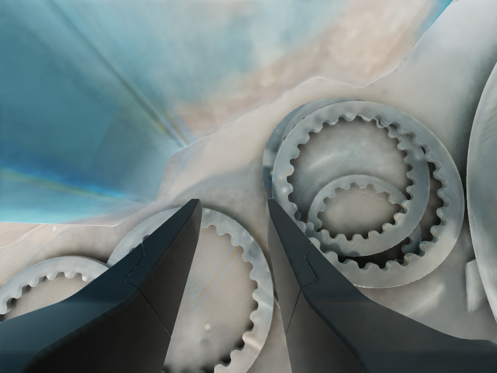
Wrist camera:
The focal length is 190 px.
L/R of the small toothed steel ring at [320, 196] w.r.t. gripper = right
fingertip-nearest of the toothed steel ring at [421, 186], the spot at [287, 160] = spot at [287, 160]
fingertips to the small toothed steel ring at [320, 196] along approach axis (inches) = 1.2
the spot at [158, 210] left-right relation to gripper = left
fingertip plane to the spot at [223, 228] (inches) = 0.6
